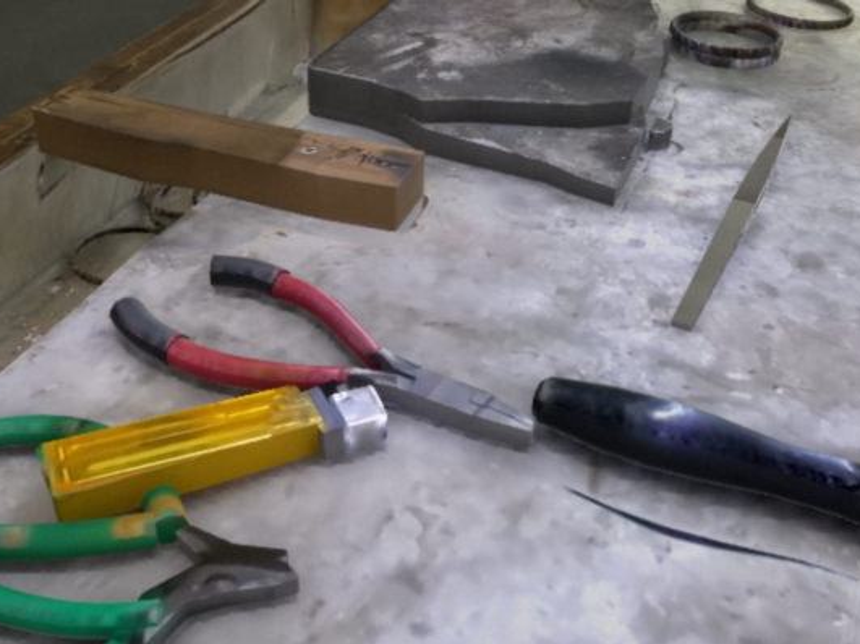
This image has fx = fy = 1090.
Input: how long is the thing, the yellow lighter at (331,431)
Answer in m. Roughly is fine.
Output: approximately 0.09m
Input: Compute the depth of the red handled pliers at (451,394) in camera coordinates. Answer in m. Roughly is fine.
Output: approximately 0.32m
